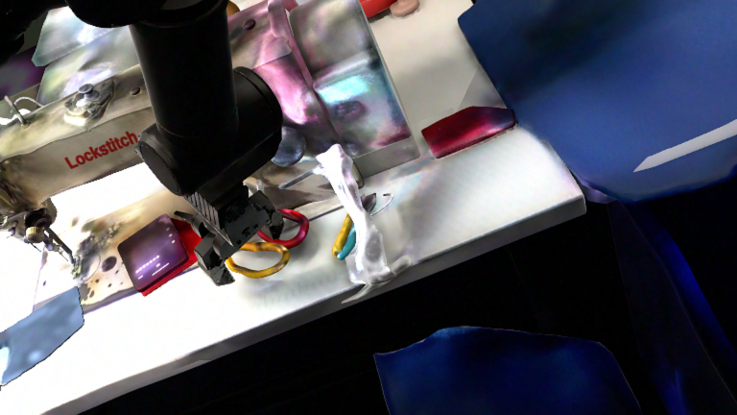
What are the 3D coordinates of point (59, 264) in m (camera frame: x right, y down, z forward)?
(-0.496, 0.092, 1.228)

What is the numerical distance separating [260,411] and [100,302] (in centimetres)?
62.2

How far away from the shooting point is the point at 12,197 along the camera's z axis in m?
1.024

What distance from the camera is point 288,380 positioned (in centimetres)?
162.0

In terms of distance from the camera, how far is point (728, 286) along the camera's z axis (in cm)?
142.8

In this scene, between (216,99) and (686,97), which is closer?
(216,99)

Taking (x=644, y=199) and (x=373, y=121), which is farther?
(x=373, y=121)

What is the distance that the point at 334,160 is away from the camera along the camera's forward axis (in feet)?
3.313

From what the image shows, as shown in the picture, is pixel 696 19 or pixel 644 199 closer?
pixel 644 199

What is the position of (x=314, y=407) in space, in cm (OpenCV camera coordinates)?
(-12.2, 45.1, 172.2)

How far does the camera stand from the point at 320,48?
0.951m

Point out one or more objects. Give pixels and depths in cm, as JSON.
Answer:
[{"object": "pink curved strip", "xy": [282, 30], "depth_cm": 94.3}, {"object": "dark purple box", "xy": [149, 254], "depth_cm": 114.2}, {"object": "dark red tapered block", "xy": [443, 134], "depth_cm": 107.2}, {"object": "scissors", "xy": [295, 216], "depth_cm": 104.8}, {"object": "white cloth rag", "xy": [361, 259], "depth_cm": 95.9}]

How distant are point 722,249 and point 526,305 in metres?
0.387

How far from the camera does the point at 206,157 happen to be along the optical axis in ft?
2.275

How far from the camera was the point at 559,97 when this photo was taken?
1046mm

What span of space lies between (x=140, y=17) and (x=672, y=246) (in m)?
0.758

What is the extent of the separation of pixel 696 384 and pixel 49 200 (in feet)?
3.165

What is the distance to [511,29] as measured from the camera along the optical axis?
1.168 m
